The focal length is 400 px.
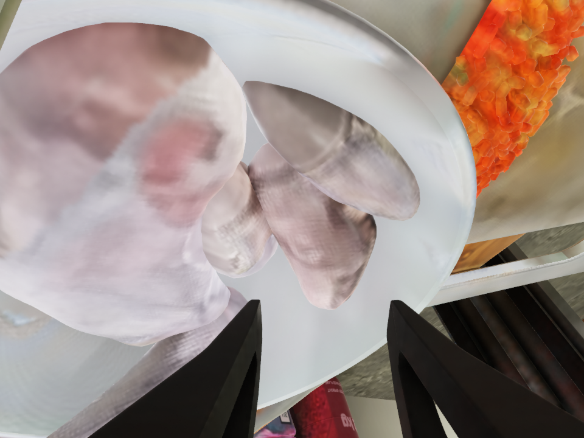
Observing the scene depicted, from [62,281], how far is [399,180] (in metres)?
0.094

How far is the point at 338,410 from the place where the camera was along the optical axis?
1805mm

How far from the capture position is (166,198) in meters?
0.101

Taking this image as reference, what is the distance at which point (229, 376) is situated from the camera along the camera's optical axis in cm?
7.5

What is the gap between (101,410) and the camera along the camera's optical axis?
0.137 meters

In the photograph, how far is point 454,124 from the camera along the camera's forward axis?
0.084m

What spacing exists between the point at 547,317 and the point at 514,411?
0.342m

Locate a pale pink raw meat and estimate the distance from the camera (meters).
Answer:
[114,212], 0.098 meters

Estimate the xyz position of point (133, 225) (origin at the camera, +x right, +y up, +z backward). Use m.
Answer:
(-0.040, -0.002, -0.104)

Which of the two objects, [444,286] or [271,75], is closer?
[271,75]

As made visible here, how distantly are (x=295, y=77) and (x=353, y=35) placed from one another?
0.116ft

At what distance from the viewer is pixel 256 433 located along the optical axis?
147.0cm

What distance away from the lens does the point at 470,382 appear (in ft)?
0.230

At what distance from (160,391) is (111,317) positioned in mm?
69

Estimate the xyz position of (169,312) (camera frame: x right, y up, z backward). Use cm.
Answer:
(-4.1, -3.2, -13.8)

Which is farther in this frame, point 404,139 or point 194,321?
point 194,321

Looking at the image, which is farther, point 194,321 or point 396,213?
point 194,321

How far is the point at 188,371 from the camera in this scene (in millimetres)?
75
